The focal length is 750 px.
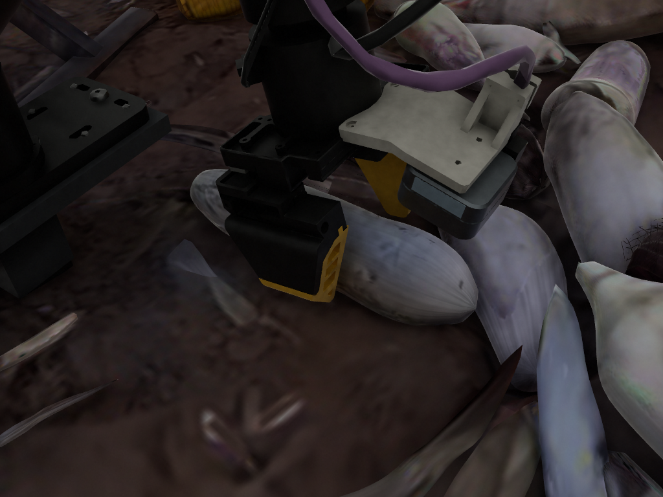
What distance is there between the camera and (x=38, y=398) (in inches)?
15.48

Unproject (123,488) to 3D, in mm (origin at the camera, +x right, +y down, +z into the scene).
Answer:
(-99, 114, 356)

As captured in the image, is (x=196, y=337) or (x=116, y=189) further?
(x=116, y=189)

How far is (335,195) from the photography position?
50.3cm

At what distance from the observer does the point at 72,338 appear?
1.384ft

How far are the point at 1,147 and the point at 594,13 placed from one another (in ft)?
1.443

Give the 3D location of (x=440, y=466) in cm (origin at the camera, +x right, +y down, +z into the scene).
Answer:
(4.5, 9.1, 31.3)

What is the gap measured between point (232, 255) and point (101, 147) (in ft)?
0.326

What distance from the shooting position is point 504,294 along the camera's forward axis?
385 millimetres

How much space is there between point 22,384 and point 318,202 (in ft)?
0.619

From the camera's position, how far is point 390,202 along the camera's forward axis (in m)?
0.457

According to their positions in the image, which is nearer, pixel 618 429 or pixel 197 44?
pixel 618 429

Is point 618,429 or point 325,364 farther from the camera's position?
point 325,364

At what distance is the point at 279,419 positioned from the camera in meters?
0.375

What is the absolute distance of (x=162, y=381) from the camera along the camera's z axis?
0.398 m

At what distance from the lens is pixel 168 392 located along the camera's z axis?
1.288 ft

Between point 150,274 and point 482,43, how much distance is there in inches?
12.68
